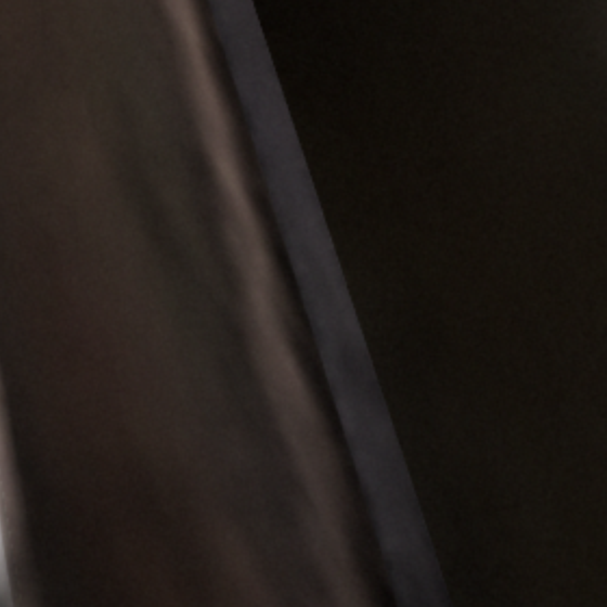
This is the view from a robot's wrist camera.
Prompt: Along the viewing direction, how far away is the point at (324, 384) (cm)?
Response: Its depth is about 11.9 cm.

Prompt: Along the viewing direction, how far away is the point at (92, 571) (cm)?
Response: Its depth is about 10.0 cm.

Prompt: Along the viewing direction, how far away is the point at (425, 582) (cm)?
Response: Its depth is about 11.6 cm.

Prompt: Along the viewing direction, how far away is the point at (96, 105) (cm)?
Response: Its depth is about 12.5 cm.

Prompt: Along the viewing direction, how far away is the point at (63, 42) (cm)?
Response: Its depth is about 12.7 cm.

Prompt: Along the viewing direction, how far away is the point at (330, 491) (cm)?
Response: Its depth is about 11.4 cm.

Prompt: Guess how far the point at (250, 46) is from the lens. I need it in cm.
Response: 14.1 cm, roughly.

